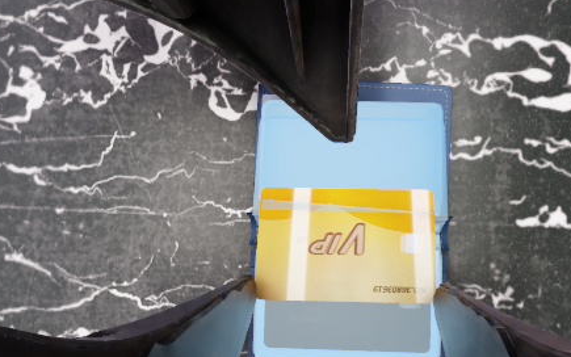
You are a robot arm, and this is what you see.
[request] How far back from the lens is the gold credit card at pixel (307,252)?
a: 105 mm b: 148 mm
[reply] b
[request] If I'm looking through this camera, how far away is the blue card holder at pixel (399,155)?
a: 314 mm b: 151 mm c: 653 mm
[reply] b
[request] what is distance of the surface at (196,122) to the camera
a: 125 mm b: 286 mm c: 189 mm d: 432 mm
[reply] c
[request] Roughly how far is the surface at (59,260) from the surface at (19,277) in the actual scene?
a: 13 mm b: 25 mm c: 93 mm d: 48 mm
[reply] b
